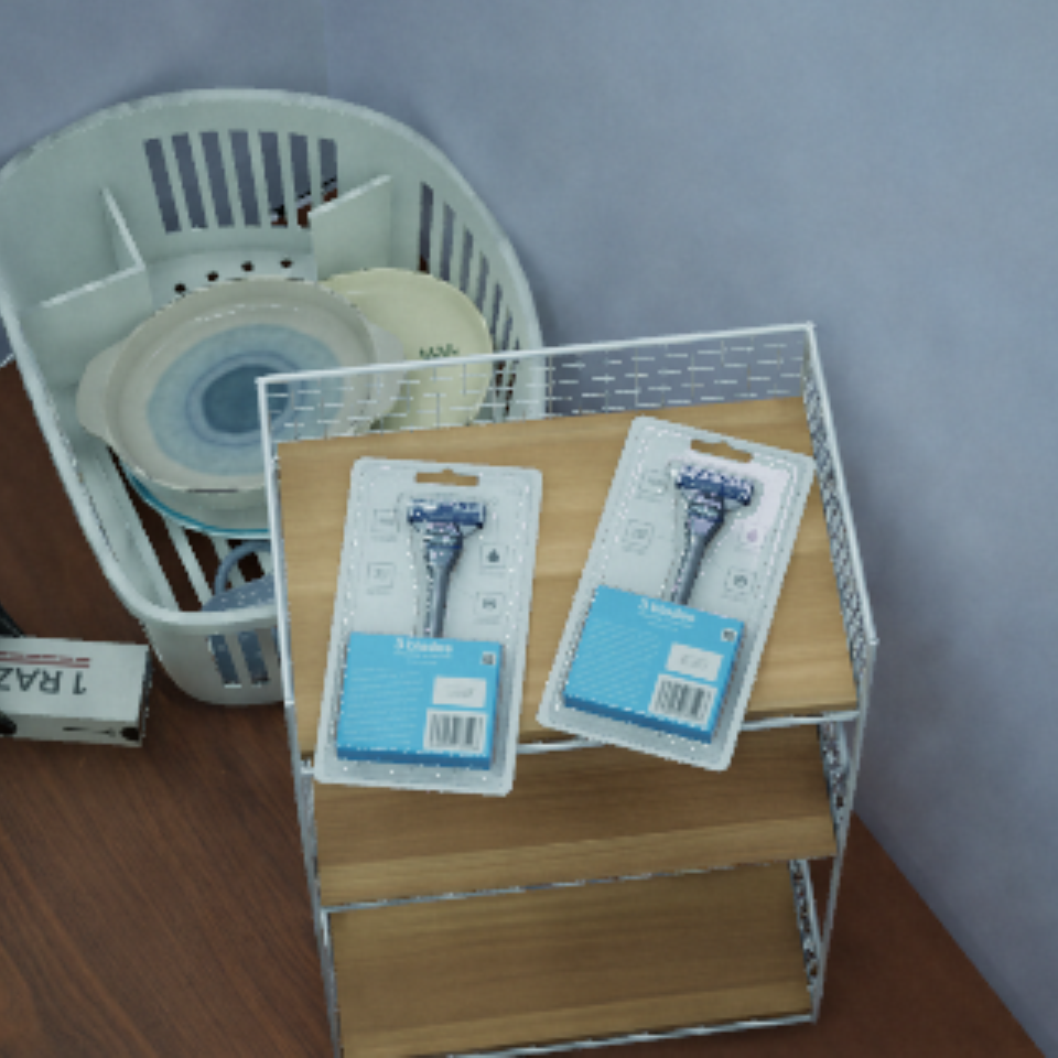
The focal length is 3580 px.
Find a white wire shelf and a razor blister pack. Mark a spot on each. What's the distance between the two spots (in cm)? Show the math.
White wire shelf: at (838, 567), depth: about 191.2 cm
Razor blister pack: at (722, 573), depth: about 191.1 cm
Gap across the image: about 6.2 cm
Depth gap = 191.2 - 191.1 = 0.1 cm
Total distance = sqrt(gap across the image^2 + depth gap^2) = sqrt(6.2^2 + 0.1^2) = 6.2 cm
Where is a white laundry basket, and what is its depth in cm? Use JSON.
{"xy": [104, 266], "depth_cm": 249.5}
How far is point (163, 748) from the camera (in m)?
2.330
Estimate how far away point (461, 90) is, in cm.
227.6
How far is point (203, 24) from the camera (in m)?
2.384
